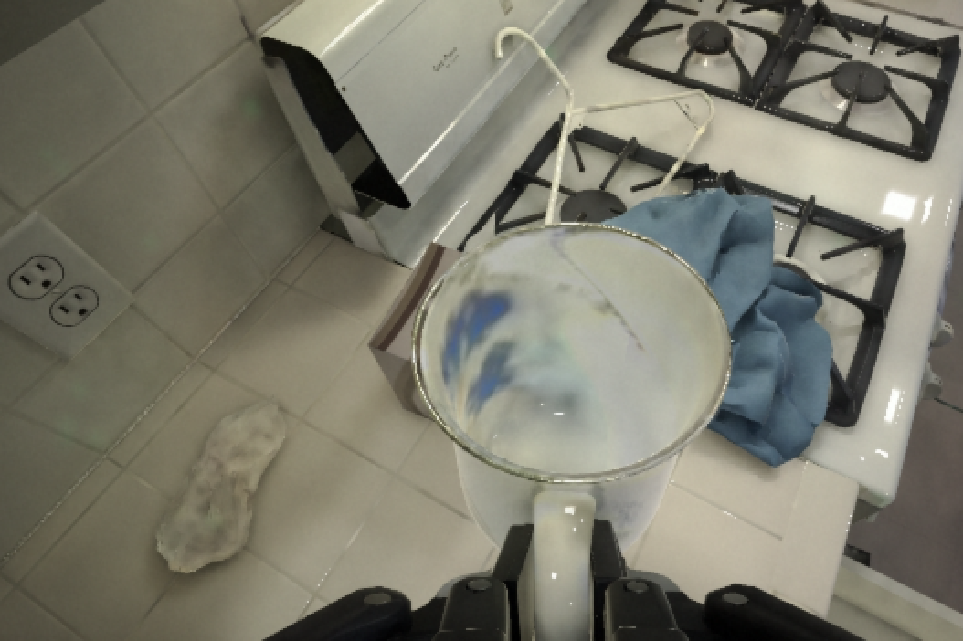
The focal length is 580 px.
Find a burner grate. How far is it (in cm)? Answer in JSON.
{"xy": [814, 13], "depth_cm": 89.7}
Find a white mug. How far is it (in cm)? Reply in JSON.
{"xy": [558, 342], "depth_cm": 22.8}
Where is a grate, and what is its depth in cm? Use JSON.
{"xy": [651, 8], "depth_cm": 89.9}
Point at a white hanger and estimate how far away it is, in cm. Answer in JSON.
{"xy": [572, 114], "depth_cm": 63.3}
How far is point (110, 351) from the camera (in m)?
0.499
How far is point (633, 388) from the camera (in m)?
0.229
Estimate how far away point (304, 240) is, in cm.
66.2
